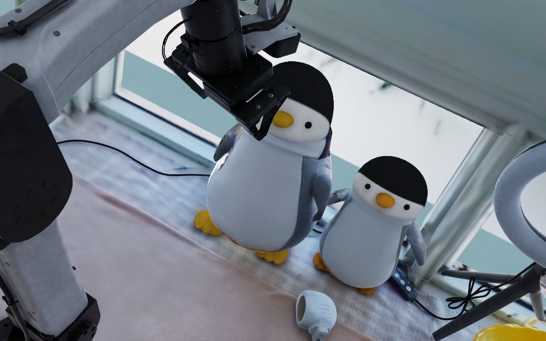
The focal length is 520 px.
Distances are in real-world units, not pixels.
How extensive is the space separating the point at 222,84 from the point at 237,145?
10.75 inches

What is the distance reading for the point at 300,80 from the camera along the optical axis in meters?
0.754

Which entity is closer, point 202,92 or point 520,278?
point 202,92

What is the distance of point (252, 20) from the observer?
587 mm

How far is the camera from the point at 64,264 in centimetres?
47.9

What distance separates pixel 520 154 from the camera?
618 millimetres

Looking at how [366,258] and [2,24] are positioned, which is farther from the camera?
[366,258]

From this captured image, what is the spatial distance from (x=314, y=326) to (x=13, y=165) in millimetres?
546

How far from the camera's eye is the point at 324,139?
801mm

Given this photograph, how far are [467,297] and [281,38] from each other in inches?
20.84

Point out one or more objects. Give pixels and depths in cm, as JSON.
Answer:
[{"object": "light control box", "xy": [401, 282], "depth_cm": 90.0}, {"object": "ring light", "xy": [521, 177], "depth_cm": 61.2}, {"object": "small penguin plush", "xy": [366, 209], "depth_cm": 79.7}]

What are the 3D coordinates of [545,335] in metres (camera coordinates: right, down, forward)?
(0.443, 0.270, 0.841)

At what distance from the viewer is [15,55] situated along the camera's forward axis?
31.2cm

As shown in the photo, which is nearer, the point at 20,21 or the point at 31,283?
the point at 20,21

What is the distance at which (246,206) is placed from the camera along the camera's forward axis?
81.1cm

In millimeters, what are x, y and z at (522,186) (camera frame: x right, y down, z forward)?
(303, 19, 626)

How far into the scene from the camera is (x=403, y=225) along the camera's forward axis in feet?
2.621

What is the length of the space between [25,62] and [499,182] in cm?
55.4
